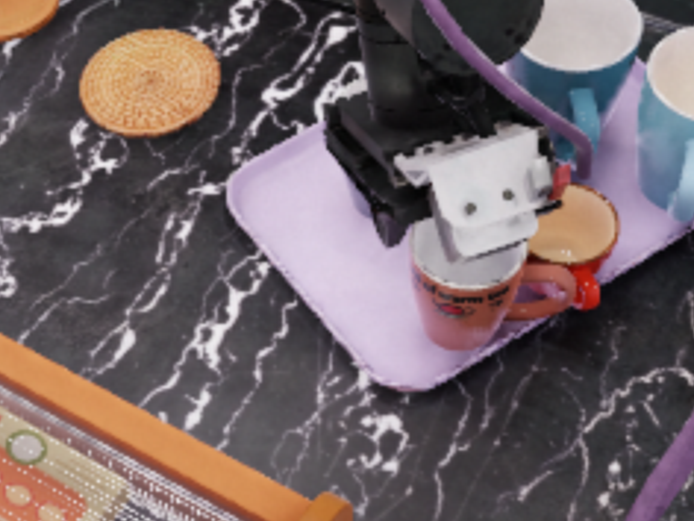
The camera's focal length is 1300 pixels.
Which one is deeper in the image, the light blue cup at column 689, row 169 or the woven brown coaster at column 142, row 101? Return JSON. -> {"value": "woven brown coaster"}
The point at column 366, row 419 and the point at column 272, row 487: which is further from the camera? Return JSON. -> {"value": "point at column 366, row 419"}
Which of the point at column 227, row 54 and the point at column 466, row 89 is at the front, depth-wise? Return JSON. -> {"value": "point at column 466, row 89"}
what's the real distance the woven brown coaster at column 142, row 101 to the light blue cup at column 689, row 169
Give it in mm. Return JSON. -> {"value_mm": 394}
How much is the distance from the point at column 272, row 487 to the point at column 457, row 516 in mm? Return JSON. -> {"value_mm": 338}
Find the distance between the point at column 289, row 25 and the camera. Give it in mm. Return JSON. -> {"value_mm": 1033}
